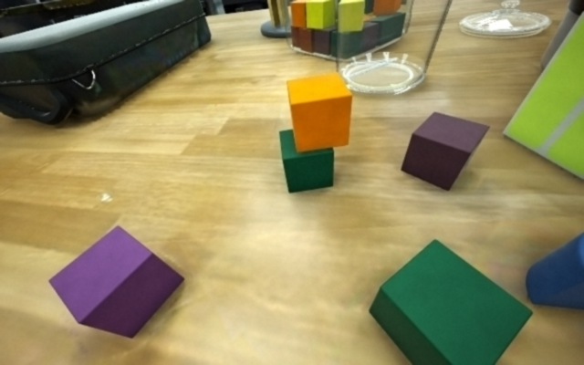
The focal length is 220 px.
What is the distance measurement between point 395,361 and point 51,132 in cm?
33.0

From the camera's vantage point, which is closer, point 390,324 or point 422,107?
point 390,324

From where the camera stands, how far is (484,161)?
124 mm

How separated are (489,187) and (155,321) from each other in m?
0.166

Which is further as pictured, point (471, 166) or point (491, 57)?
point (491, 57)

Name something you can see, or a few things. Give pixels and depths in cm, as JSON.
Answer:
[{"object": "small orange cube", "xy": [332, 109], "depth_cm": 9.3}, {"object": "small green cube", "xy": [416, 306], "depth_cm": 5.8}, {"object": "dark green case", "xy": [99, 68], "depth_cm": 22.3}, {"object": "small dark purple cube", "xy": [430, 154], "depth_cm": 10.8}, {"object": "clear jar lid", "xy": [503, 24], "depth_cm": 24.8}]

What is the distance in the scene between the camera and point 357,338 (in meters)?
0.075

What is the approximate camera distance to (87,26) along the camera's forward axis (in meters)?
0.219

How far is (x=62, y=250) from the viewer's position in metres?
0.117

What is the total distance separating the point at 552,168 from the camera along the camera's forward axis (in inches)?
4.54

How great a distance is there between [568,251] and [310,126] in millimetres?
94

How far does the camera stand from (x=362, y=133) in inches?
6.15

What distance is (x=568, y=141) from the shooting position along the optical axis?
4.28 inches

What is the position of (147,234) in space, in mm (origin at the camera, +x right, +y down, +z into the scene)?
(-77, 28, 117)

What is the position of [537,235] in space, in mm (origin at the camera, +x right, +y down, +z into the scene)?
(103, 22, 92)

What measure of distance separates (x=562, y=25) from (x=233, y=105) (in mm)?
270

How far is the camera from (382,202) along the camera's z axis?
11.3cm

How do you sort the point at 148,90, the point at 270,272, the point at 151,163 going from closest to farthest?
the point at 270,272 < the point at 151,163 < the point at 148,90
